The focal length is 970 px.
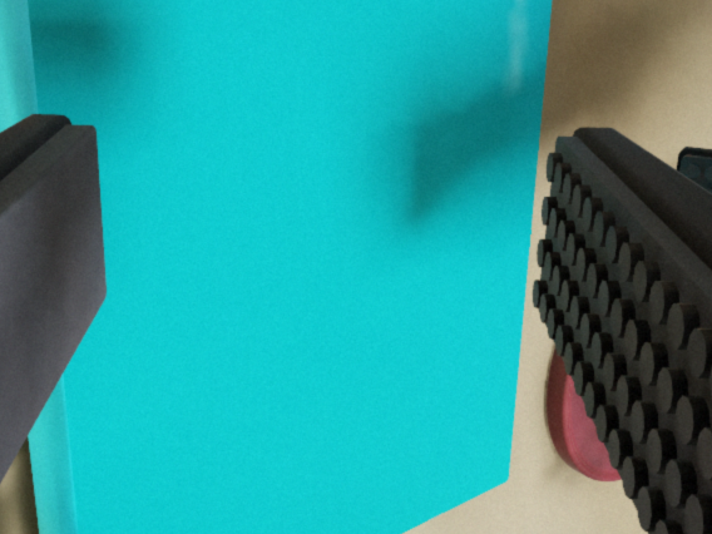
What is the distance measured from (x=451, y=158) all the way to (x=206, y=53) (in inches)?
2.65

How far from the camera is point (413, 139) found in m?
0.203

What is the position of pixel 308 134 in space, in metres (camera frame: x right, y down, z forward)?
(-0.009, -0.025, 0.185)

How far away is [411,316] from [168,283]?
0.065 metres

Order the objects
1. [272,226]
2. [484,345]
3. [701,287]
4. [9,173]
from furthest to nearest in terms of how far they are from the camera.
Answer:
[484,345], [272,226], [9,173], [701,287]

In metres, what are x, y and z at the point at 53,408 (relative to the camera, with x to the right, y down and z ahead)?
(-0.054, 0.025, 0.171)

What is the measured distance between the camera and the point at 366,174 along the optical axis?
0.198 meters

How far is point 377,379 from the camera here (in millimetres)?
218

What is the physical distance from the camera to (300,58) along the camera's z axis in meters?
0.178

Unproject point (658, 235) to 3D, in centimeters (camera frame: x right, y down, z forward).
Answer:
(2.3, -0.2, 7.4)

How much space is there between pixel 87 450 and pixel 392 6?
0.333 feet

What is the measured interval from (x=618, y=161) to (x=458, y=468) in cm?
16.7

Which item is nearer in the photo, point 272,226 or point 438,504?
point 272,226

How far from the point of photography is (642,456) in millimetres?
75

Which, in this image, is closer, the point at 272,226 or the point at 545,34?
the point at 272,226

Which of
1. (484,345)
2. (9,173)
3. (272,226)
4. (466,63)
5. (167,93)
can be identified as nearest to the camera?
(9,173)

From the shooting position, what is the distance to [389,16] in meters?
0.189

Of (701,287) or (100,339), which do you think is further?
(100,339)

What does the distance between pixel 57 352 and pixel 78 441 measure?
8.7 centimetres

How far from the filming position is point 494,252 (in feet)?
0.760

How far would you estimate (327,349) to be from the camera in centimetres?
20.5

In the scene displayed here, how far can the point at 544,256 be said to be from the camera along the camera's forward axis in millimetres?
105

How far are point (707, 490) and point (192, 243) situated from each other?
126 millimetres
